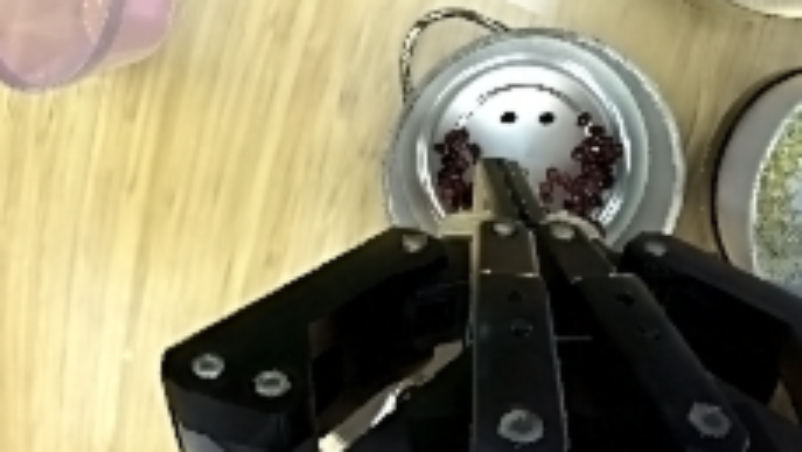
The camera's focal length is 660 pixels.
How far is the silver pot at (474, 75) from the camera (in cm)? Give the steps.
True size ≈ 12.3 cm
Opposite edges: (399, 114), (682, 161)
Size in the image = √((682 - 399)² + (161 - 114)²) = 287 px
Distance = focal length × true size / size in the image = 660 × 12.3 / 287 = 28.3 cm
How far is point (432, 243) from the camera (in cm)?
12.2
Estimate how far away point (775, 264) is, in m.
0.305
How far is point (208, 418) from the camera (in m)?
0.085
